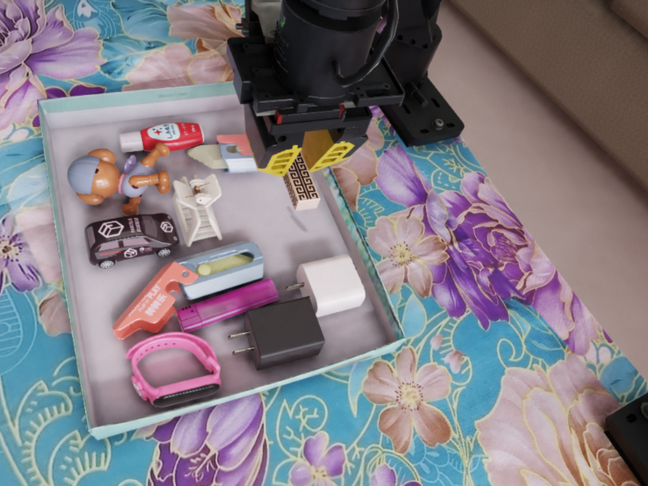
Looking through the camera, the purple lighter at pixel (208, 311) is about 40.8 centimeters away.
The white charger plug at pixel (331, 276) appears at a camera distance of 42.9 centimeters.
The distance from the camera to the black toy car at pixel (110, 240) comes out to 40.3 centimeters.
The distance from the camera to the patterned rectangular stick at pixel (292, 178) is 40.0 centimeters.
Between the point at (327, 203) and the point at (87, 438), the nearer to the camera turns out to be the point at (87, 438).
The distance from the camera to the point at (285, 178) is 40.8 centimeters.
